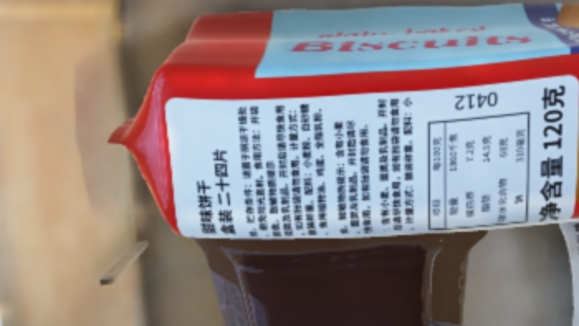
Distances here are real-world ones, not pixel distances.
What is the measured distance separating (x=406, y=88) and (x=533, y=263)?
0.096m

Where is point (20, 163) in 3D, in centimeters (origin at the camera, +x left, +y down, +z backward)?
(5.4, 0.0, -18.8)

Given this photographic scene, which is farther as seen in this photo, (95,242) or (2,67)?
(95,242)

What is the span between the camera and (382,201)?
19.7cm

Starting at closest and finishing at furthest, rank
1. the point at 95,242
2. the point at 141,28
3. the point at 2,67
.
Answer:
the point at 2,67 < the point at 95,242 < the point at 141,28

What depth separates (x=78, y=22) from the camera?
222 millimetres

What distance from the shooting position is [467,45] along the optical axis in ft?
0.667

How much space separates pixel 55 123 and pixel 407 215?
0.260 ft

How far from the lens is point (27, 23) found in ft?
0.635

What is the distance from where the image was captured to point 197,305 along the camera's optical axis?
10.59 inches

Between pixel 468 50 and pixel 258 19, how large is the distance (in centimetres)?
6.3

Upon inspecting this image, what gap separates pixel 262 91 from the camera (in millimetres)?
191

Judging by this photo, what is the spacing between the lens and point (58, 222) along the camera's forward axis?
0.680ft

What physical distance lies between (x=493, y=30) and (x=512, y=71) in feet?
0.111

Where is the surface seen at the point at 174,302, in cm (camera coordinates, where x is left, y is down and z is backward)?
(3.3, 4.0, -26.9)

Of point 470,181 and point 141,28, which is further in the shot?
point 141,28

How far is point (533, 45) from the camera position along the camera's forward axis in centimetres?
19.9
